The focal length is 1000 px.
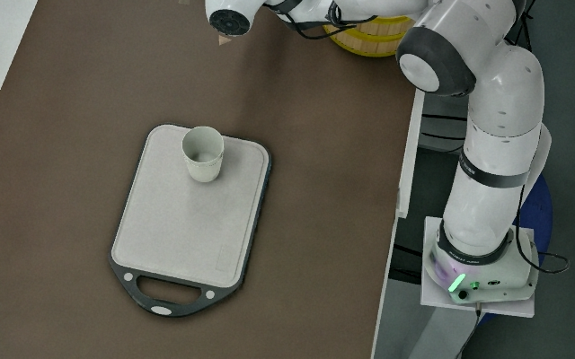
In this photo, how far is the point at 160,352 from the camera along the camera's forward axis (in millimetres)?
1734

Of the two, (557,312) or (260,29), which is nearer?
(260,29)

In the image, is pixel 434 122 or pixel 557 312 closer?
pixel 557 312

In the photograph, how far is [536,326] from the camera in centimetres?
259.3

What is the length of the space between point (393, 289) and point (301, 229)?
0.81 meters

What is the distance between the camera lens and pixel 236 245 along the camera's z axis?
1816 mm

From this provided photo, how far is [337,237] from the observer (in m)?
1.84

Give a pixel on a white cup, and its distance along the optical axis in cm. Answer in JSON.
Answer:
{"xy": [196, 173], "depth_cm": 182.8}

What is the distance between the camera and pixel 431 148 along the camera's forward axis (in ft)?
9.21

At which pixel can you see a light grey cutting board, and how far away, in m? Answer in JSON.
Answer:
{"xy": [172, 205], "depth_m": 1.846}

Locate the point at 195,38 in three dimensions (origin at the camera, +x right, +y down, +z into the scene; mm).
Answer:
(-188, -290, 2040)

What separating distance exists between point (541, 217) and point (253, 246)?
1.18 meters

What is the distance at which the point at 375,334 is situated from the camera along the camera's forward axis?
1.76 m

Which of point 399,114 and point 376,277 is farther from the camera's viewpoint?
point 399,114

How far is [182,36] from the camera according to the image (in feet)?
6.70

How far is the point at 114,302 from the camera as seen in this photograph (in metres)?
1.77

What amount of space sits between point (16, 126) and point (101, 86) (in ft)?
0.60

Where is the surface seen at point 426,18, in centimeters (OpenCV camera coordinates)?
(19.3, -22.4, 138.3)

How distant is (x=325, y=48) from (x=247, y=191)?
14.85 inches
